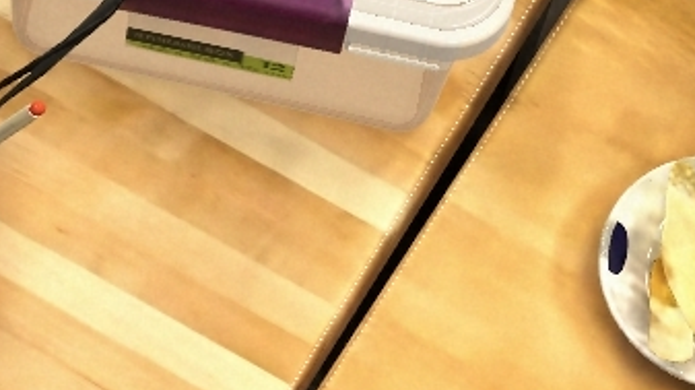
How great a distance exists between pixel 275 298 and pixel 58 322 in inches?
4.53

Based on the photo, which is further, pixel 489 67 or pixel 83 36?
pixel 489 67

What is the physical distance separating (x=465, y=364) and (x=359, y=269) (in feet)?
0.249

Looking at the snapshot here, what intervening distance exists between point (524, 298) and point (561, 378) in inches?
1.94

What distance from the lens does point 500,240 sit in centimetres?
183.8

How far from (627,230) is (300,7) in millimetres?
245

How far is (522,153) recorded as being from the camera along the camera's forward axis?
6.114 ft

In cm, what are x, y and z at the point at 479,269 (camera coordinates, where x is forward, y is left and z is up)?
(182.9, -7.0, -4.0)

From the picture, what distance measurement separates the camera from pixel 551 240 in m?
1.842

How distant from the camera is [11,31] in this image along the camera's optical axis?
1858 mm

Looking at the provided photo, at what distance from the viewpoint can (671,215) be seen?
72.29 inches

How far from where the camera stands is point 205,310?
1.799m

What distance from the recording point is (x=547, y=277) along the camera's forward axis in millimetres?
1832

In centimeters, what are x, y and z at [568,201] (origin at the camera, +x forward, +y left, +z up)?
(185.4, -11.9, -0.3)

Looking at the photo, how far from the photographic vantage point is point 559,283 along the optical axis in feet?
6.007

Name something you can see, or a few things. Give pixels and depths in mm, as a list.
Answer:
- plastic storage box (209,13): 1710 mm
- white plate (630,294): 1818 mm
